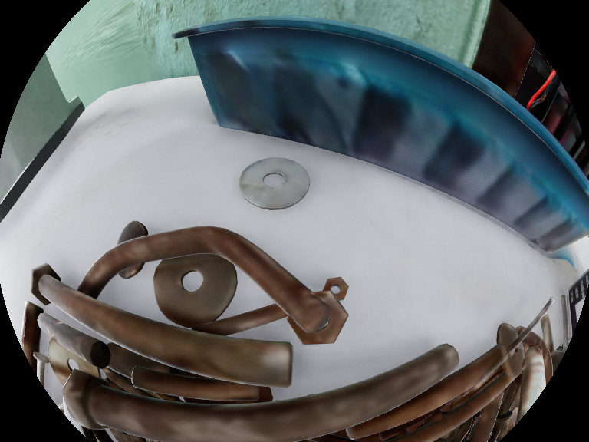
For this image, determine the depth of the flat washer at (279, 197). Use centimeters. Just the number.
=> 7.4
How far do you reckon the large rusty bolt at (179, 346) is from the spot at pixel (277, 366)? Use centimeters. Just the number.
=> 1.9
Figure out whether the spot at pixel (373, 209) or the spot at pixel (169, 326) is nearer the camera.
=> spot at pixel (169, 326)
What's farther from the viewpoint: the spot at pixel (277, 366) or the spot at pixel (325, 119)?
=> spot at pixel (325, 119)
What's the range from the camera to the large rusty bolt at (179, 346)? Use centimeters. Just the number.
=> 3.0
